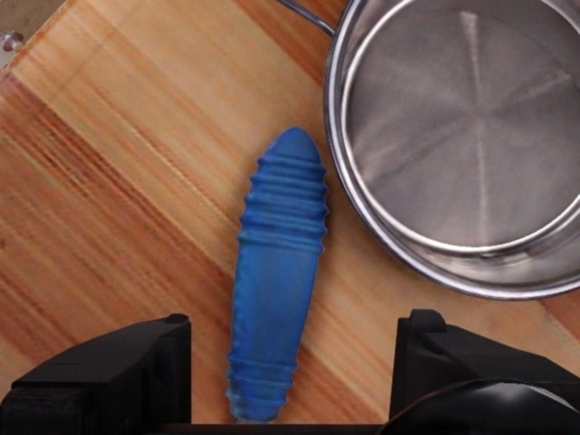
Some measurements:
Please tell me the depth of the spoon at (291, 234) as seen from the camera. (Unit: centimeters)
15.3cm
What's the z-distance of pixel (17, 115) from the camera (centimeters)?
16.4cm
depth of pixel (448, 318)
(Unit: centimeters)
17.1cm
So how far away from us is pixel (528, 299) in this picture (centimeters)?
14.2cm
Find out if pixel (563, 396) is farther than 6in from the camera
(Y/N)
N
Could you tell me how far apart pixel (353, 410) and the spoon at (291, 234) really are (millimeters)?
62mm
